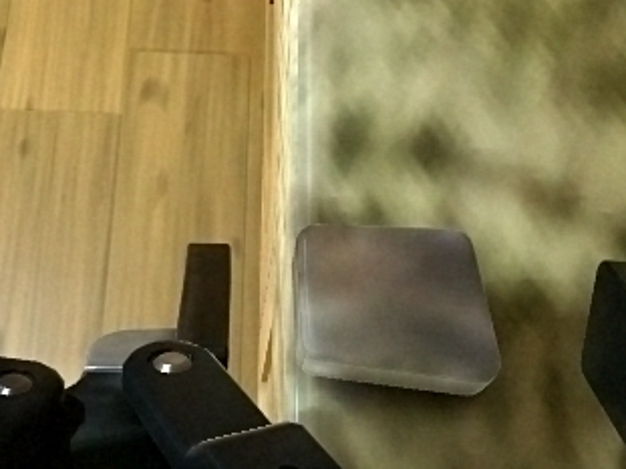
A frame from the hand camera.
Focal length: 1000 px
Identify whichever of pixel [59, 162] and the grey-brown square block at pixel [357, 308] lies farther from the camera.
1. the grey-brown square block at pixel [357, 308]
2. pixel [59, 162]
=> 2
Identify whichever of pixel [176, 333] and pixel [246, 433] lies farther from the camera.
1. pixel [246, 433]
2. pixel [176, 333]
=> 2
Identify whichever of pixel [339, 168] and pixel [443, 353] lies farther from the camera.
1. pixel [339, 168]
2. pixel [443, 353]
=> 1
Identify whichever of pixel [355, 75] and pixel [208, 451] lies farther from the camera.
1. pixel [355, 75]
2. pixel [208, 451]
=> 1
